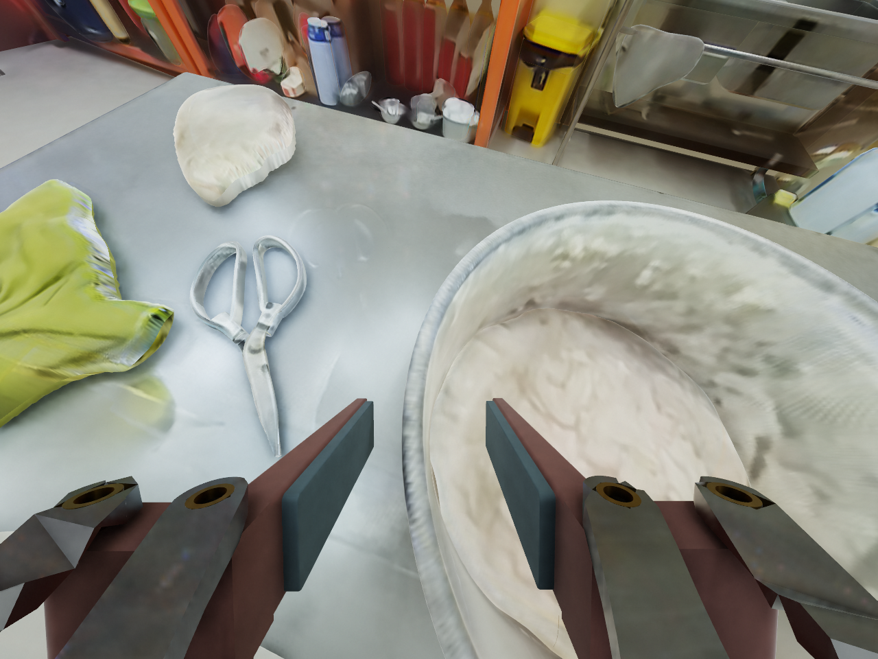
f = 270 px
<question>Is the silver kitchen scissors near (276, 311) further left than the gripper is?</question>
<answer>Yes.</answer>
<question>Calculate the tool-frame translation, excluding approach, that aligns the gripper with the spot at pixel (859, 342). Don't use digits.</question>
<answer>Right two hundred fourteen millimetres, then up thirty-one millimetres.</answer>
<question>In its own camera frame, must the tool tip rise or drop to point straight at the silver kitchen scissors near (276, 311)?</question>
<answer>Up.</answer>
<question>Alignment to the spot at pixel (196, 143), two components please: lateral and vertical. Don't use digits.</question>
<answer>Left two hundred sixty-four millimetres, then up two hundred thirty-seven millimetres.</answer>
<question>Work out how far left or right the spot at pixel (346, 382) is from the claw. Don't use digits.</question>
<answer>Left seventy-two millimetres.</answer>
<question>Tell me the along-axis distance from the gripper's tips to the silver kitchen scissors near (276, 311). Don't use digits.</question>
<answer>One hundred twenty-two millimetres.</answer>
